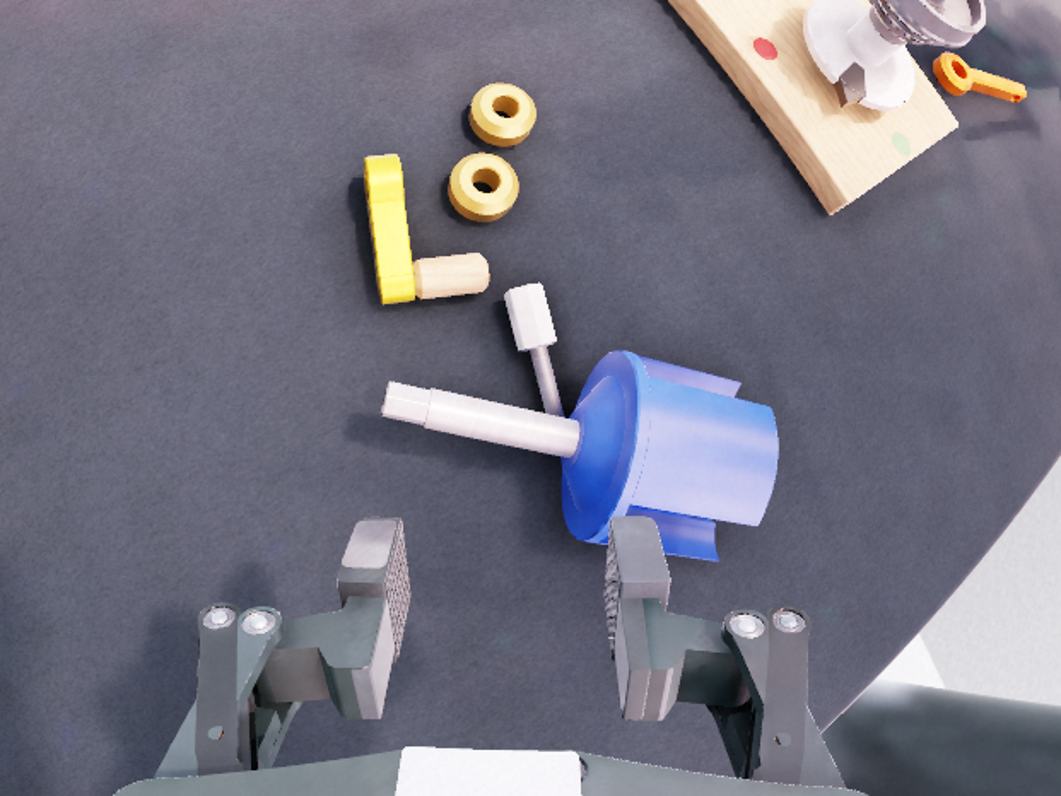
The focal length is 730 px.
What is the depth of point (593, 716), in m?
0.246
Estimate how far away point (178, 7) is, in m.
0.254
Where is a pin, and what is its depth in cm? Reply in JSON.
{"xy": [530, 333], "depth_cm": 25.0}
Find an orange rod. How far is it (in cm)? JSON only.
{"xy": [947, 69], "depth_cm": 33.6}
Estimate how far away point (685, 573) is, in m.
0.263
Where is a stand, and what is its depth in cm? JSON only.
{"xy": [853, 76], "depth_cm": 28.2}
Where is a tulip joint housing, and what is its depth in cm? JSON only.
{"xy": [638, 405], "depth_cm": 20.4}
